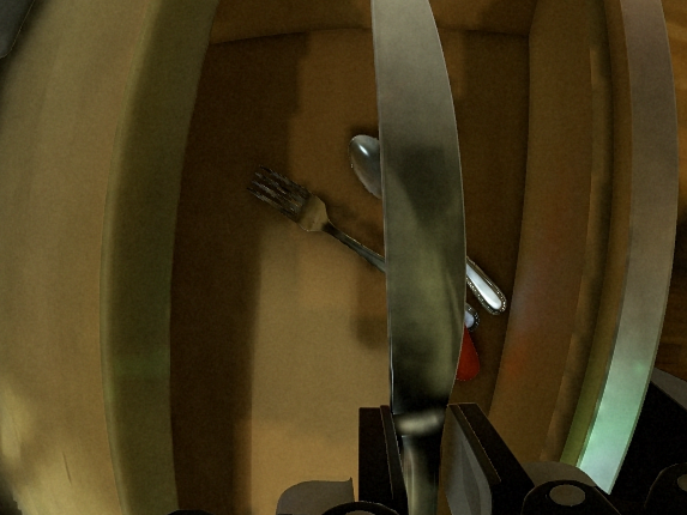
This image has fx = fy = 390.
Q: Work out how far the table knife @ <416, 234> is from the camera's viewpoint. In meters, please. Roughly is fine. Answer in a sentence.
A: From where the picture was taken, the table knife @ <416, 234> is about 0.08 m away.
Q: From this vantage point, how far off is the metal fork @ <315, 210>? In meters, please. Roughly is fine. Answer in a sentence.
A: Looking through the camera, the metal fork @ <315, 210> is about 0.29 m away.
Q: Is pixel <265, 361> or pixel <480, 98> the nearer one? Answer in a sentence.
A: Between pixel <265, 361> and pixel <480, 98>, the lens is nearest to pixel <480, 98>.
